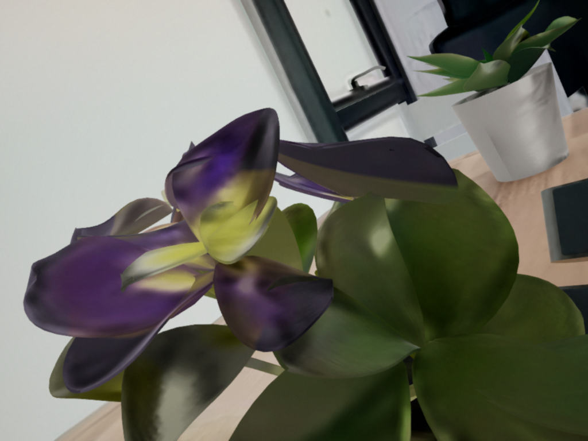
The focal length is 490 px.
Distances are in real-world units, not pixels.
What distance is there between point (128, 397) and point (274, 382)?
0.02 m

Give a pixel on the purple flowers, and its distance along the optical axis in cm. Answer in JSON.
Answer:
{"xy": [364, 352], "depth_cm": 7.0}

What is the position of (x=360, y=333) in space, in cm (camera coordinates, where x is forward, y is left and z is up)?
(7.8, -1.1, -1.8)

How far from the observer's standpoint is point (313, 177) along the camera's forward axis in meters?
0.11

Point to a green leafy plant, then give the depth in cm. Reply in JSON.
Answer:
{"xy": [519, 119], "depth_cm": 49.4}

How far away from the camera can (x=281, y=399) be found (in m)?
0.08

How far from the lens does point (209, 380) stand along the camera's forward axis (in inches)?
3.07

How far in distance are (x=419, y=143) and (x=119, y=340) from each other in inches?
2.29

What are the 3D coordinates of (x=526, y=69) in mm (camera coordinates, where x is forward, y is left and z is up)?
(519, -244, 159)

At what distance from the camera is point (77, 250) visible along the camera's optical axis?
3.71 inches

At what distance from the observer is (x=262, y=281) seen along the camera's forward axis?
0.08 m

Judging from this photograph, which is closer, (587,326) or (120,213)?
(120,213)

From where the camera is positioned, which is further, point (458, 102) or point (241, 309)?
point (458, 102)

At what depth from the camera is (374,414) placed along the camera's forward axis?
0.258 feet

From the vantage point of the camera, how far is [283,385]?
0.263ft

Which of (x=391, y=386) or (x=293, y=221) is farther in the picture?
(x=293, y=221)

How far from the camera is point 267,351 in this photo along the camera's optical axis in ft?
0.20

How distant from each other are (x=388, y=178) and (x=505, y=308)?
42mm

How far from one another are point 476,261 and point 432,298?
12 mm
